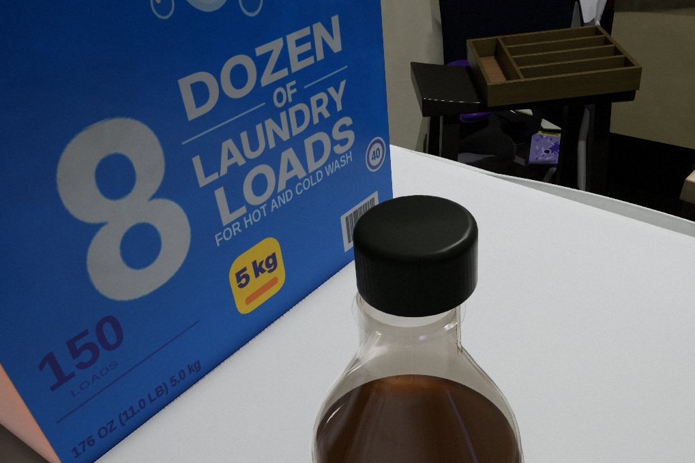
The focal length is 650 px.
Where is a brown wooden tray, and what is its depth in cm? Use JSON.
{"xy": [513, 58], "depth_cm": 137.9}
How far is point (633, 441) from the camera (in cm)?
34.1
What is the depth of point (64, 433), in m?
0.318
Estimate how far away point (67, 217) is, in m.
0.281
